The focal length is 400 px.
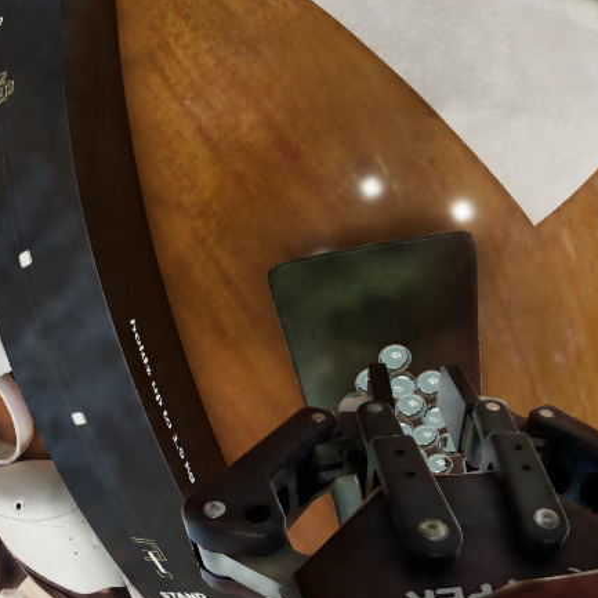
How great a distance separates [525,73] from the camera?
0.590ft

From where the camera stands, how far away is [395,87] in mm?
194

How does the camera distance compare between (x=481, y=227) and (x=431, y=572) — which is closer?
(x=431, y=572)

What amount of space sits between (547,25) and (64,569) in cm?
46.6

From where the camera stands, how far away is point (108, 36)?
18.9 centimetres

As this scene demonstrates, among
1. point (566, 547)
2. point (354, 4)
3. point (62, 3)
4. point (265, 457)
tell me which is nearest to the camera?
point (566, 547)

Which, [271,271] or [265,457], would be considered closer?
[265,457]

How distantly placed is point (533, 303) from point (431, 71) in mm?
149

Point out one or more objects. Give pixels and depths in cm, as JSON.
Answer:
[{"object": "long black box", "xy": [98, 269], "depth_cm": 16.4}, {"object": "dark tray", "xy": [337, 303], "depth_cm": 19.8}]

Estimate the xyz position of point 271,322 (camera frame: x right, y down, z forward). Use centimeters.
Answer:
(-1.6, 1.4, 23.0)

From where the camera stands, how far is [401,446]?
93 mm

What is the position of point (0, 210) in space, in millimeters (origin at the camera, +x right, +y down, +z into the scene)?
(-154, -48, 162)

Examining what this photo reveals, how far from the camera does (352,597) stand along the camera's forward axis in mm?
57

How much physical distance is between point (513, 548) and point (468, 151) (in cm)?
19.8

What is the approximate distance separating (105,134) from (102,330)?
10.4cm

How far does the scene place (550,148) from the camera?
0.188m

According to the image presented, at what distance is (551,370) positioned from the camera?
8.50 inches

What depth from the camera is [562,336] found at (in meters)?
0.211
